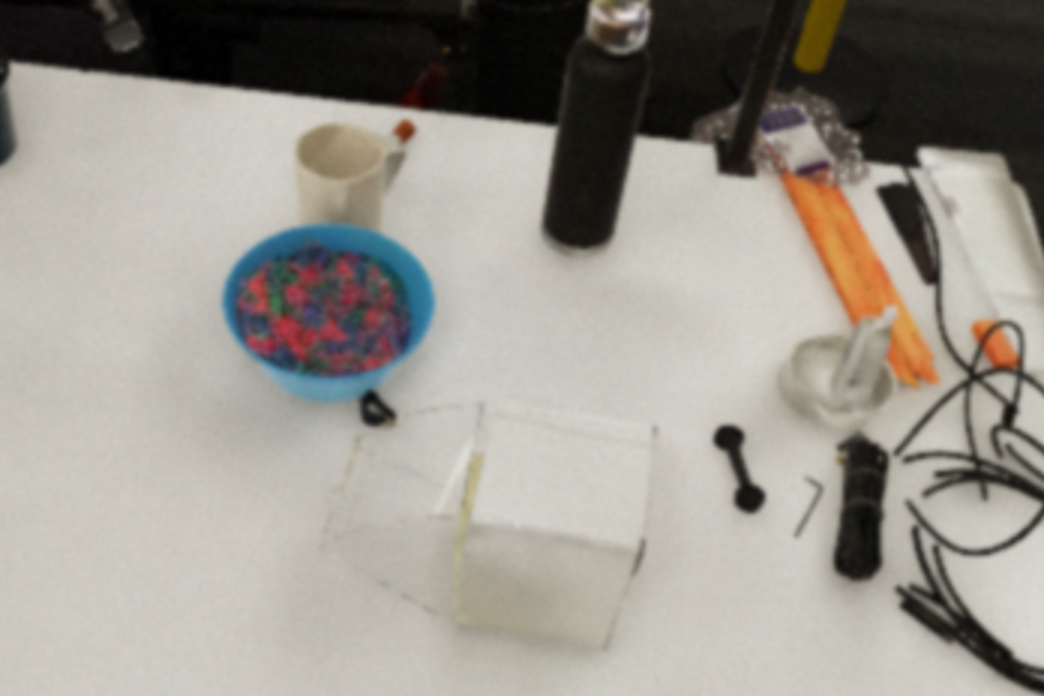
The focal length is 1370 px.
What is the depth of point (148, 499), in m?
1.071
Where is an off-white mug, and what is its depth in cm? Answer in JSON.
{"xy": [346, 187], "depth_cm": 120.8}
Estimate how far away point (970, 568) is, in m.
1.122
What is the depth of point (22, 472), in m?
1.074
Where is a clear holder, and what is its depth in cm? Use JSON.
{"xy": [553, 520], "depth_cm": 94.0}
